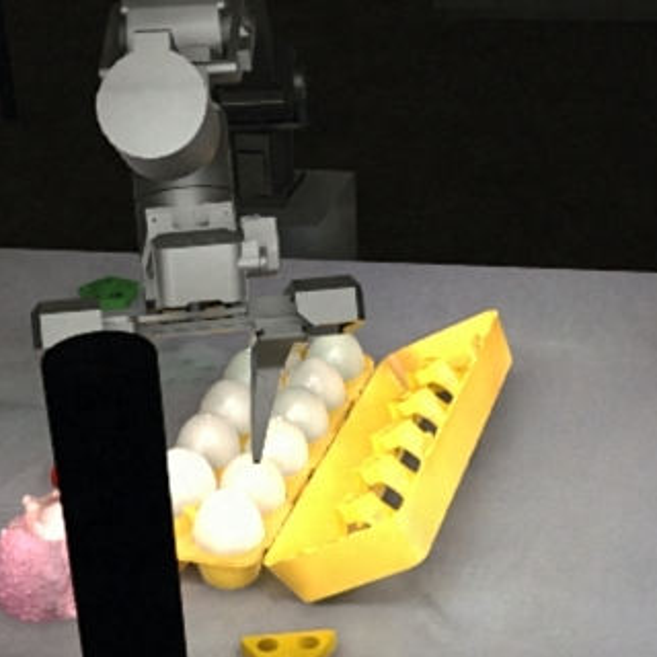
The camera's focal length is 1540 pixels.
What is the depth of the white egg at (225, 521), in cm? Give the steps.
Real size ≈ 3.9 cm
Edges: (195, 521), (262, 521)
Size in the image = 262 − 195 = 67 px
Distance from the camera = focal length × real size / size in the image = 1540 × 3.9 / 67 = 89.6 cm
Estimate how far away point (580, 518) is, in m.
0.93
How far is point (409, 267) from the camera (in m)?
1.27
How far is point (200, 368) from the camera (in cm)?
114.4
